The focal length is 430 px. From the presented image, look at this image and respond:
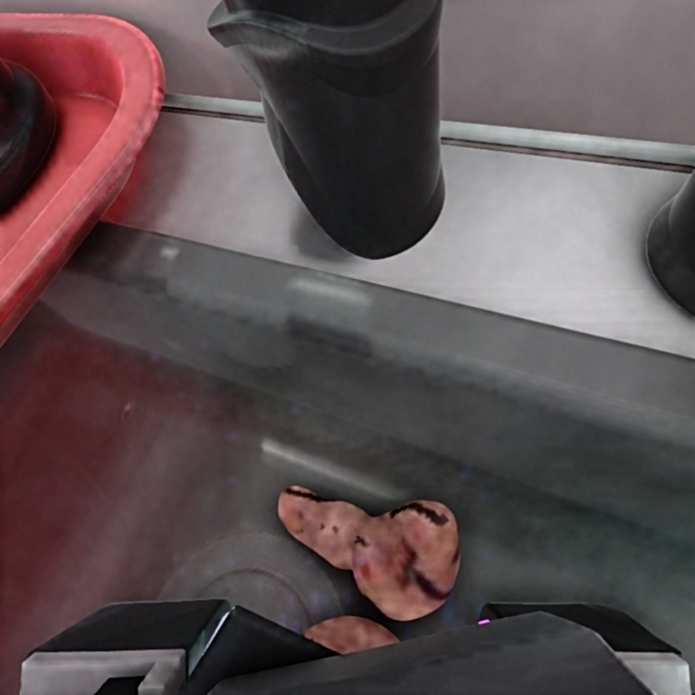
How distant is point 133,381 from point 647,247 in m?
0.171

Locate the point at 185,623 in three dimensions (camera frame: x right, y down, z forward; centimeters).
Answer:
(-3.0, 5.2, 8.1)

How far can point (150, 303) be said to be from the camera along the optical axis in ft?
0.382

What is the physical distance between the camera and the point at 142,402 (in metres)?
0.168

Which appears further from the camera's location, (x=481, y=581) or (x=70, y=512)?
(x=70, y=512)

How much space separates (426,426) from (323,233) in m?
0.055

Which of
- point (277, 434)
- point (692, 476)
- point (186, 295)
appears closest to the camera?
point (692, 476)

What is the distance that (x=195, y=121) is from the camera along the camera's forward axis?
0.140 meters

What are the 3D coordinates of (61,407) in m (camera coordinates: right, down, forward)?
(-0.115, 0.024, 0.174)

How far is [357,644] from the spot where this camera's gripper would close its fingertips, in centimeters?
1.0

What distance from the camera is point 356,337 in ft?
0.296

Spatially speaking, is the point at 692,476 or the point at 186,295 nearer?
the point at 692,476

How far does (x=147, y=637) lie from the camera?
7.6cm

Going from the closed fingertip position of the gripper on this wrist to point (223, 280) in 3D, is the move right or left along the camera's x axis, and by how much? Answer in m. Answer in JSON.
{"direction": "left", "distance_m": 0.031}

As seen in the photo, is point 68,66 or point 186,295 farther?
point 68,66

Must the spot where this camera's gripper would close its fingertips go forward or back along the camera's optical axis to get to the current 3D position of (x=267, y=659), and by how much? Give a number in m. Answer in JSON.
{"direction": "back", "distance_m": 0.067}

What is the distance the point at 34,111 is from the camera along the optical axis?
0.422 ft

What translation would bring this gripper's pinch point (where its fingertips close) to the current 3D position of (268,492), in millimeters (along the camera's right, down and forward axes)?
(-28, -20, 41)

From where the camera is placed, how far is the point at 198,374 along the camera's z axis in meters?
0.155

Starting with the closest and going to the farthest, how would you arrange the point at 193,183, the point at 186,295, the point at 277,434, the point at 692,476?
the point at 692,476 → the point at 186,295 → the point at 193,183 → the point at 277,434

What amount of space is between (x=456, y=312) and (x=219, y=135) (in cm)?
9.7

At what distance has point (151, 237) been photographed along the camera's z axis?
0.374 ft

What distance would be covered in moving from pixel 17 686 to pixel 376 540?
122 millimetres

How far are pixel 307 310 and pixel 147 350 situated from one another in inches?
3.60

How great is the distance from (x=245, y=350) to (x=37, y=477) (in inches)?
4.31

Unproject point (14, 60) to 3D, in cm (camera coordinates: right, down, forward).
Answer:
(-11.5, -9.9, 15.0)

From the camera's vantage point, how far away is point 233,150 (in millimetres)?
130
